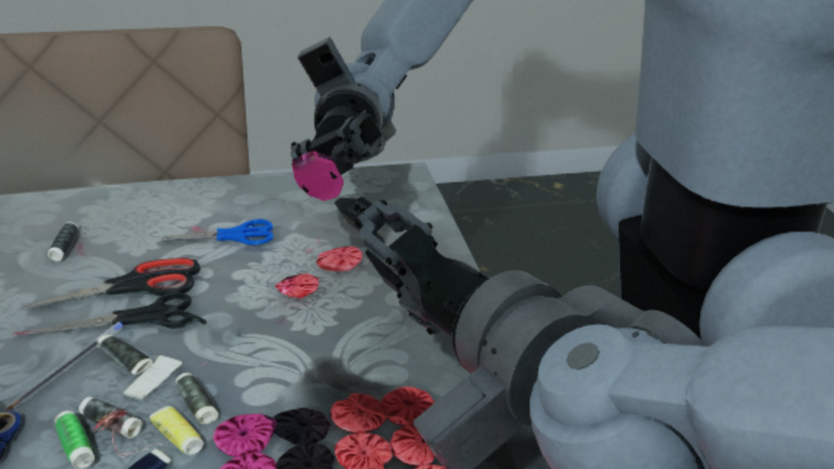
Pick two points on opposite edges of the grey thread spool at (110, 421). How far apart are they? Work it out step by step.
Physical span ≈ 5.8 cm
Edge pixels: (81, 403), (135, 436)
Span in the image = √((135 − 81)² + (436 − 403)²) = 63 px
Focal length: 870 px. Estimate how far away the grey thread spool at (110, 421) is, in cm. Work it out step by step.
Depth = focal length × physical span / span in the image = 870 × 5.8 / 63 = 80.1 cm
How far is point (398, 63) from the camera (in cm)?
103.5
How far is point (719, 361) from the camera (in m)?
0.418
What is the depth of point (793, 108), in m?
0.638
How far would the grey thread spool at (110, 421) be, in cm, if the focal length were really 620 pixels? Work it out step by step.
Depth = focal length × physical span / span in the image = 620 × 5.8 / 63 = 57.1 cm
